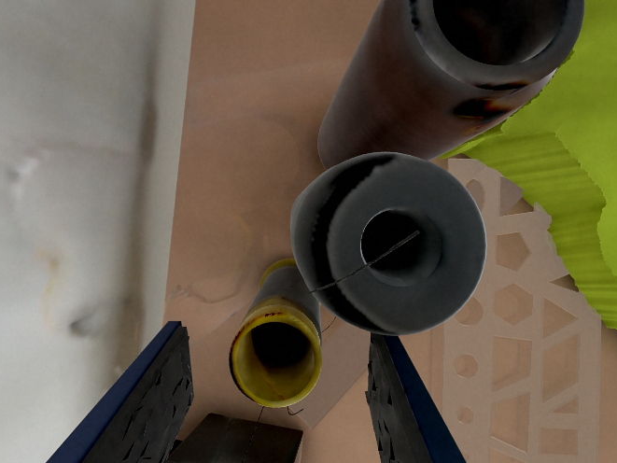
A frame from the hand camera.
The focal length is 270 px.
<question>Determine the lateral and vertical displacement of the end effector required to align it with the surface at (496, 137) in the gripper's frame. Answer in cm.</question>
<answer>Right by 10.7 cm / up by 6.7 cm</answer>
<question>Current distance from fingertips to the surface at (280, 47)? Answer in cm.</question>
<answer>About 16.5 cm</answer>
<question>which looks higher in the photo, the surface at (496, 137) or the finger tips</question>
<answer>The surface at (496, 137)</answer>
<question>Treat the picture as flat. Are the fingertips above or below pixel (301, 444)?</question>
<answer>Above</answer>
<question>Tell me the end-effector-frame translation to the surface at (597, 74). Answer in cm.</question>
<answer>Right by 13.6 cm / up by 9.4 cm / forward by 6.0 cm</answer>
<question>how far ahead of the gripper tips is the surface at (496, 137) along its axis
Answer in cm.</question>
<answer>About 7.8 cm</answer>
